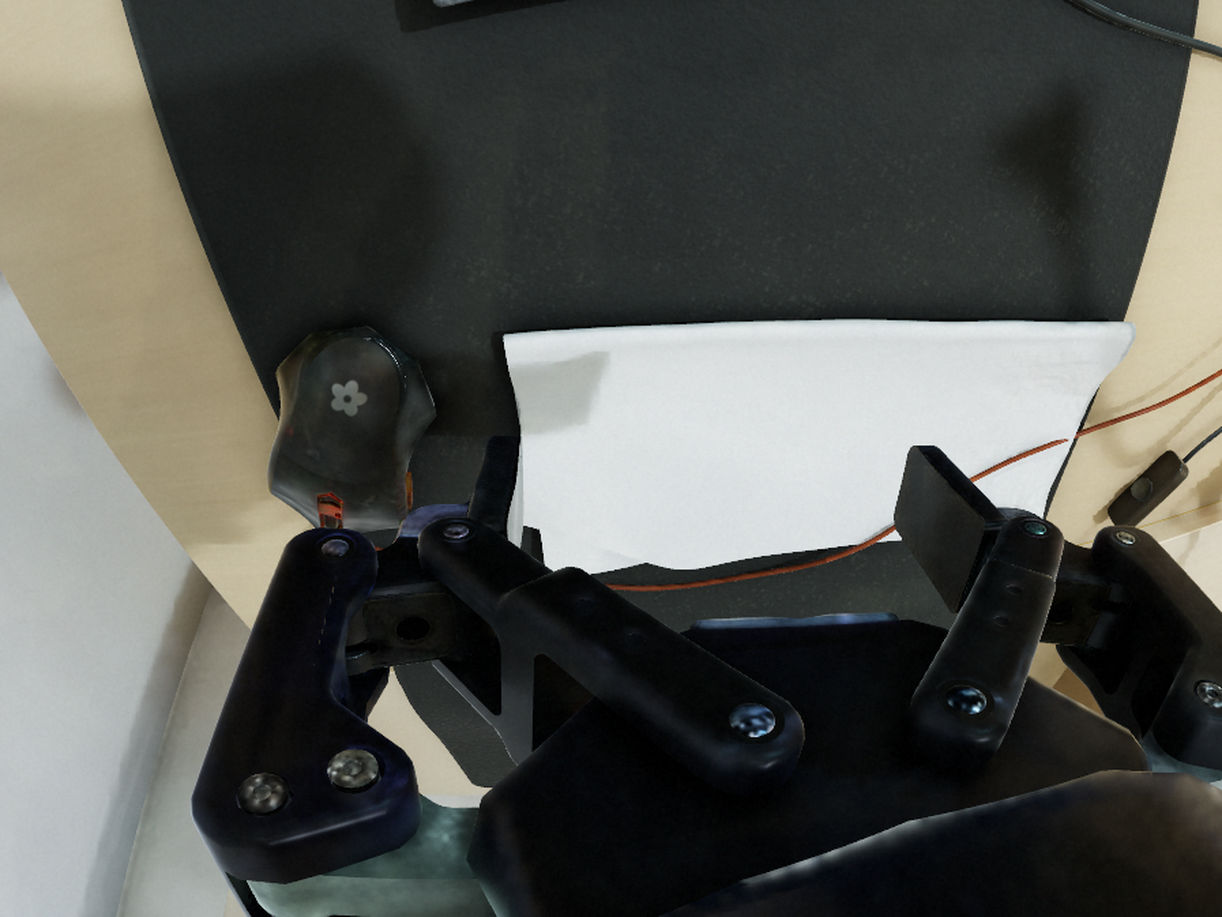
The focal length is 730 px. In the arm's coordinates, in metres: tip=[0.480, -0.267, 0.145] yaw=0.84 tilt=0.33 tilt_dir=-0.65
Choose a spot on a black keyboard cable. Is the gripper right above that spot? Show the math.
Black keyboard cable: pixel (1191, 44)
Going straight down, the gripper lands at: (661, 231)
Gap right in the image ~ 0.208 m
Gap up in the image ~ 0.106 m
Image right, in the arm's axes = (cos(yaw), sin(yaw)) = (cos(0.84), sin(0.84)) = (0.667, 0.745)
Image up, in the arm's axes = (-sin(yaw), cos(yaw)) = (-0.745, 0.667)
Move = gap right * image right + gap up * image up = 0.208 * (0.667, 0.745) + 0.106 * (-0.745, 0.667) = (0.060, 0.226) m
New position = tip + move = (0.480, -0.267) + (0.060, 0.226) = (0.540, -0.041) m
Distance to move = sqrt(0.060**2 + 0.226**2) = 0.234 m
Lined up (within 0.02 m)? 0.234 >= 0.02, so no
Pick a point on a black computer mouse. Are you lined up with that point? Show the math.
Black computer mouse: pixel (343, 436)
Going straight down, the gripper lands at: (661, 231)
Gap right in the image ~ -0.118 m
Gap up in the image ~ -0.071 m
Image right, in the arm's axes = (cos(yaw), sin(yaw)) = (cos(0.84), sin(0.84)) = (0.667, 0.745)
Image up, in the arm's axes = (-sin(yaw), cos(yaw)) = (-0.745, 0.667)
Move = gap right * image right + gap up * image up = -0.118 * (0.667, 0.745) + (-0.071) * (-0.745, 0.667) = (-0.026, -0.135) m
New position = tip + move = (0.480, -0.267) + (-0.026, -0.135) = (0.454, -0.402) m
Distance to move = sqrt((-0.026)**2 + (-0.135)**2) = 0.137 m
Lined up (within 0.02 m)? 0.137 >= 0.02, so no
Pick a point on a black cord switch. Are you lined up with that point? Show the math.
Black cord switch: pixel (1169, 481)
Going straight down, the gripper lands at: (661, 231)
Gap right in the image ~ 0.330 m
Gap up in the image ~ -0.131 m
Image right, in the arm's axes = (cos(yaw), sin(yaw)) = (cos(0.84), sin(0.84)) = (0.667, 0.745)
Image up, in the arm's axes = (-sin(yaw), cos(yaw)) = (-0.745, 0.667)
Move = gap right * image right + gap up * image up = 0.330 * (0.667, 0.745) + (-0.131) * (-0.745, 0.667) = (0.318, 0.158) m
New position = tip + move = (0.480, -0.267) + (0.318, 0.158) = (0.798, -0.109) m
Distance to move = sqrt(0.318**2 + 0.158**2) = 0.355 m
Lined up (within 0.02 m)? 0.355 >= 0.02, so no
